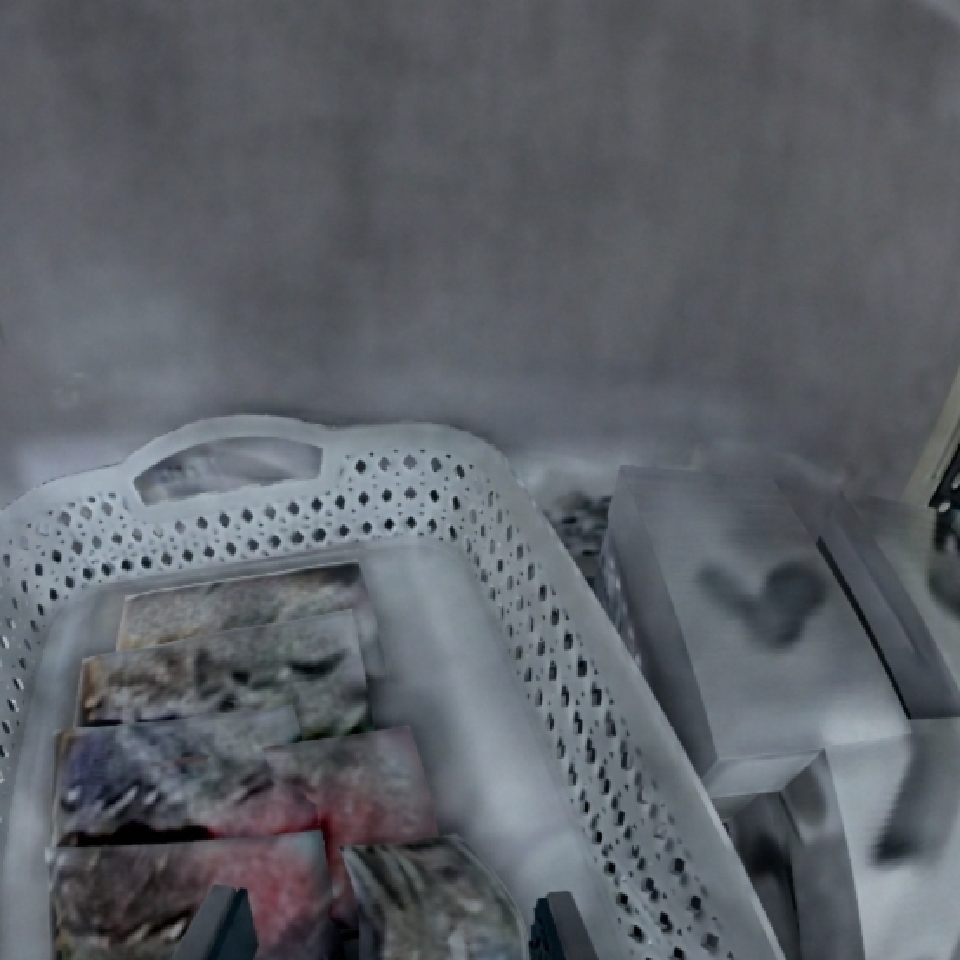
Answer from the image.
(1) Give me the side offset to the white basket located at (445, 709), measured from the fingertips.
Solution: right: 0.7 inches
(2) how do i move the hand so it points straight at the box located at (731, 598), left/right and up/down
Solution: right: 4.3 inches; up: 2.7 inches
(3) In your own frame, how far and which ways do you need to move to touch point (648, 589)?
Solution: right: 3.4 inches; up: 2.7 inches; forward: 3.2 inches
